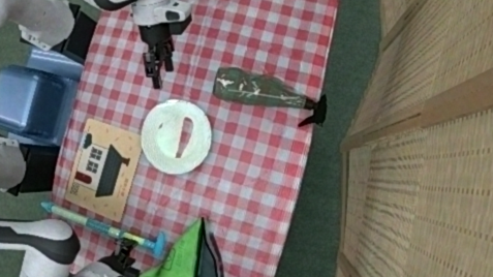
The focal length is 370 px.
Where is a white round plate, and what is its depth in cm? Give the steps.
Location: (159, 152)
Opposite edges: (150, 162), (201, 110)
Apparent size = √((201 − 150)² + (162 − 110)²) = 73 px
Physical size ≈ 20.3 cm
Distance = focal length × physical size / apparent size = 370 × 20.3 / 73 = 102.9 cm
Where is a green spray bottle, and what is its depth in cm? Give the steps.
Location: (241, 83)
Opposite edges: (215, 78), (297, 108)
Apparent size = √((297 − 215)² + (108 − 78)²) = 87 px
Physical size ≈ 22.8 cm
Distance = focal length × physical size / apparent size = 370 × 22.8 / 87 = 97.0 cm
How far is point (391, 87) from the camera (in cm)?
116.1
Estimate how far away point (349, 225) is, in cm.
147.9
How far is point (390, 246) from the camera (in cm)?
87.6
